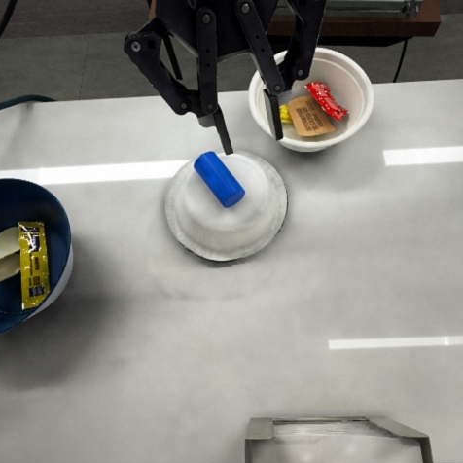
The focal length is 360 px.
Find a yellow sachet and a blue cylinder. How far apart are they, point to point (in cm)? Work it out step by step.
Yellow sachet: pixel (39, 278), depth: about 41.6 cm
Blue cylinder: pixel (210, 173), depth: about 38.9 cm
Gap in the image plane: about 23.4 cm
Depth gap = 41.6 - 38.9 = 2.7 cm
Straight-line distance = sqrt(gap in the image plane^2 + depth gap^2) = sqrt(23.4^2 + 2.7^2) = 23.6 cm
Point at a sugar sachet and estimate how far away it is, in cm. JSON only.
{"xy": [307, 117], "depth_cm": 47.4}
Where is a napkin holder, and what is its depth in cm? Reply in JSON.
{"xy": [260, 425], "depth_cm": 31.9}
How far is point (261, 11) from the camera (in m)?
0.233
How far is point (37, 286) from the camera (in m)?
0.413
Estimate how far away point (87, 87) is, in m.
1.627
